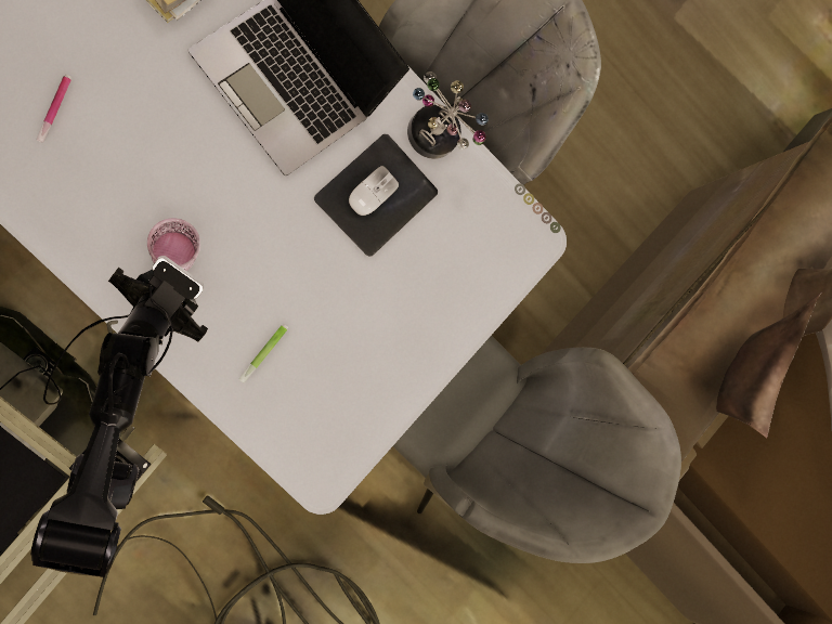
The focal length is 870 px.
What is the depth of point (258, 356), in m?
1.586
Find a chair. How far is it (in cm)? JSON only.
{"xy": [538, 449], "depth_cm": 189.0}
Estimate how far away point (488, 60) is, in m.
1.852
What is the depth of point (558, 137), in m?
1.757
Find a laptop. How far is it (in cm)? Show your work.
Pixel: (269, 73)
Endpoints: (236, 114), (369, 15)
Size in the image = sqrt((369 - 236)^2 + (114 - 15)^2) = 166 px
Real size ≈ 31.3 cm
Depth = focal length * real size / size in the image = 870 * 31.3 / 166 = 164.0 cm
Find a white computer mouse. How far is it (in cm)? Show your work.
Pixel: (369, 196)
Endpoints: (354, 210), (391, 173)
Size in the image = sqrt((391 - 354)^2 + (210 - 173)^2) = 52 px
Real size ≈ 10.5 cm
Depth = focal length * real size / size in the image = 870 * 10.5 / 52 = 175.7 cm
